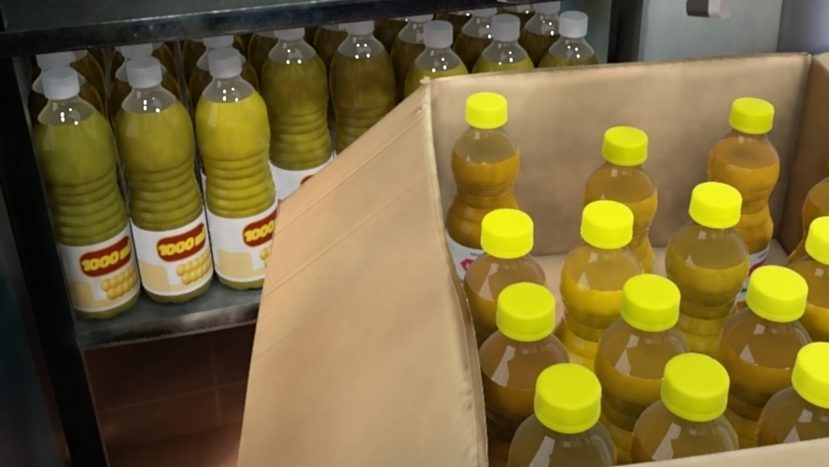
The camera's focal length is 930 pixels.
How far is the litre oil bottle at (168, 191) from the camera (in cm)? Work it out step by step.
True size ~ 7.4 cm
Edges: (128, 199), (198, 187)
Size in the image = sqrt((198 - 128)**2 + (199 - 187)**2) = 71 px
Distance from the camera = focal length * true size / size in the image = 930 * 7.4 / 71 = 96.9 cm
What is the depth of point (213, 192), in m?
1.03
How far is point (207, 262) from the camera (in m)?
1.08
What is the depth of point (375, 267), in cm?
60.6
